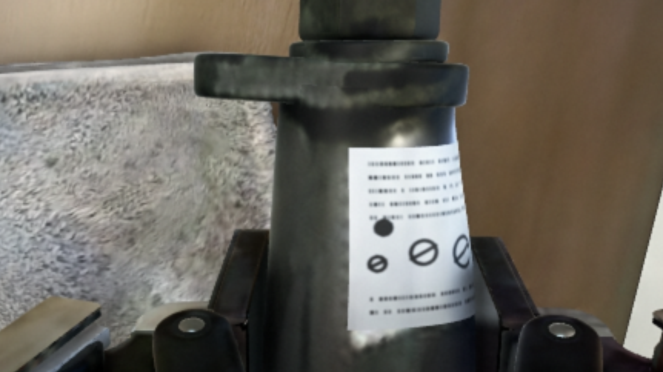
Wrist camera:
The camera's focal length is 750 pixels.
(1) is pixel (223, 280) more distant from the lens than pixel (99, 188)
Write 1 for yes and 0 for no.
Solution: 0
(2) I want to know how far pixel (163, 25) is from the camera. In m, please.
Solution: 0.346
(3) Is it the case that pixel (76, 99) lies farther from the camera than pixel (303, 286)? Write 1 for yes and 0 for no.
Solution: 1
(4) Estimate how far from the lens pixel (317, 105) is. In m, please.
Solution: 0.134
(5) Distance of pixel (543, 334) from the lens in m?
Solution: 0.114
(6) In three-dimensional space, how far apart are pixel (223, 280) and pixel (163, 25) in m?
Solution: 0.236
